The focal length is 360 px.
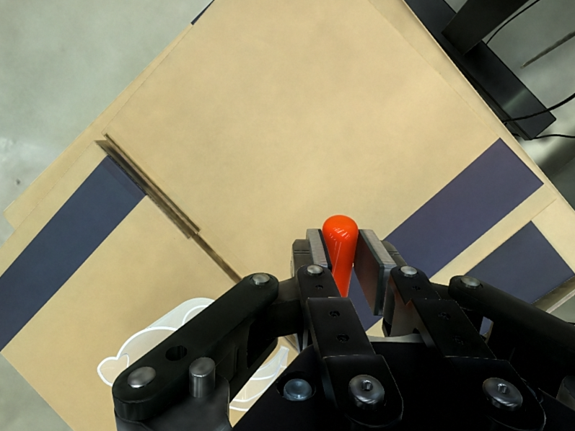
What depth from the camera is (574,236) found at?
0.406 meters

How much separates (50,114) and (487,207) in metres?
1.233

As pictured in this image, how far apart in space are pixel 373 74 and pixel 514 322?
0.245m

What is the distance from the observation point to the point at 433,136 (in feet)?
0.995

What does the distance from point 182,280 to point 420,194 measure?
0.229 meters

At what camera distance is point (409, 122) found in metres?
0.303

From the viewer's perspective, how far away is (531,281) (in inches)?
16.47

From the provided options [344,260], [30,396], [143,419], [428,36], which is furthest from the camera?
[30,396]

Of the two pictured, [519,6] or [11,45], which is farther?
[11,45]

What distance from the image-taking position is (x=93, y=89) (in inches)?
42.05

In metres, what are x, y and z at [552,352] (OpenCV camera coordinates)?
(0.069, 0.036, 0.097)

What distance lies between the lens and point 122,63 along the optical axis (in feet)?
3.429

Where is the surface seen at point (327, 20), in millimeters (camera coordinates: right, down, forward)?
(33, -160, 297)

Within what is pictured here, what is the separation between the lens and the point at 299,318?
12.0 cm

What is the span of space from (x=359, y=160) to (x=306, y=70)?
0.088 m

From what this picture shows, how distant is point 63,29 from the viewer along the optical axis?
3.457 feet

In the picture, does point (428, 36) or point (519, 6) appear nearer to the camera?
point (428, 36)

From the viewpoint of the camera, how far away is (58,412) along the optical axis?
379mm

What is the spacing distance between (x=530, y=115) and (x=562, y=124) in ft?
1.481

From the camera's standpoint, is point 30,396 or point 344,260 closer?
point 344,260

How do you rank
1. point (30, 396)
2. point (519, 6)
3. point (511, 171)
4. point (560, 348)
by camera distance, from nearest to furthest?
point (560, 348) < point (511, 171) < point (519, 6) < point (30, 396)

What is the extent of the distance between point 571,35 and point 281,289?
0.496m

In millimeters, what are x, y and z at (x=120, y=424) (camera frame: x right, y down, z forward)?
(-35, 43, 76)
